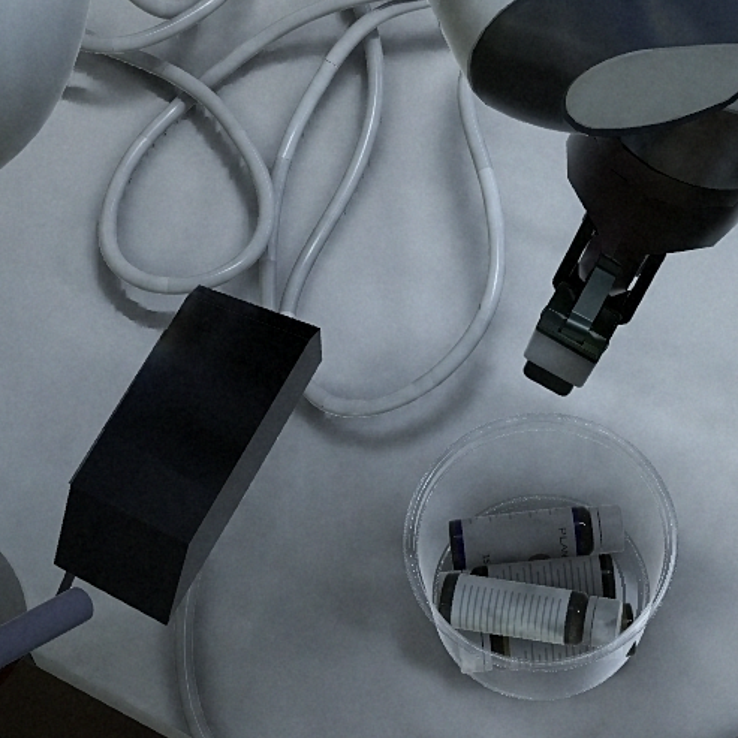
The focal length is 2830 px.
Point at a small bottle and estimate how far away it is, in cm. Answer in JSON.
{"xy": [559, 617], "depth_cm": 122.9}
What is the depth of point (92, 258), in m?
1.350
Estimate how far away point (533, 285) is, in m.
1.357
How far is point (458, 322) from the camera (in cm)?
134.6
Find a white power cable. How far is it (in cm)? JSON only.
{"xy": [265, 232], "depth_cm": 133.1}
